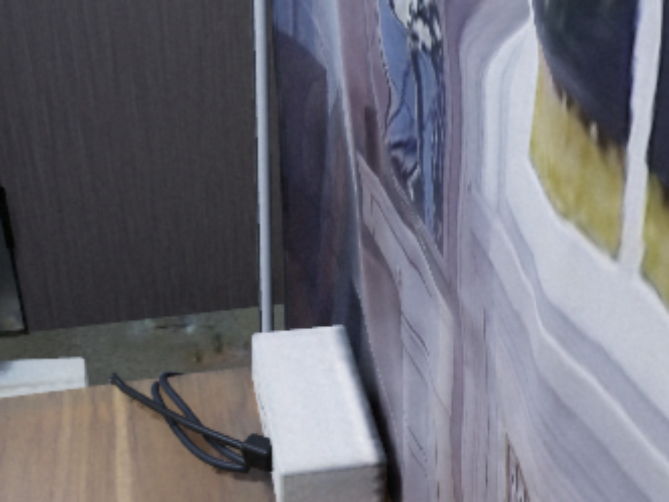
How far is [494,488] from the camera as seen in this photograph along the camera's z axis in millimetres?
501

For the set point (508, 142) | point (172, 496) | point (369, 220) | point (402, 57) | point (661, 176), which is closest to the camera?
point (661, 176)

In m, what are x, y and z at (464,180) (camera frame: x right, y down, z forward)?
(0.054, -0.029, 0.481)

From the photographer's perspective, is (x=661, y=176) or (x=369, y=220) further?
(x=369, y=220)

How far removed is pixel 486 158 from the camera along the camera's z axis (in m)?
0.449

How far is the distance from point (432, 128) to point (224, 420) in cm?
38.8

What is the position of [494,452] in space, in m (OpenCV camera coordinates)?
(0.068, 0.085, 0.494)

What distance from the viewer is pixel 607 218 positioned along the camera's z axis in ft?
1.081

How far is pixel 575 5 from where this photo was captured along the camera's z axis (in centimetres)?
31.3

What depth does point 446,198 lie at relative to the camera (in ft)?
1.669

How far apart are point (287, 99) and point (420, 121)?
0.422m

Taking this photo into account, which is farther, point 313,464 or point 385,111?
point 313,464

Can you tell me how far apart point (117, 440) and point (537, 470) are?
48.1 centimetres

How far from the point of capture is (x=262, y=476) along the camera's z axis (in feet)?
2.619

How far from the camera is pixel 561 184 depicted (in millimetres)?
351

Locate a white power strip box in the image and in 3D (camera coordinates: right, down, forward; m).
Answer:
(337, 440), at (0.002, 0.124, 0.761)

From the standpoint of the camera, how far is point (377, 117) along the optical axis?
2.165 feet
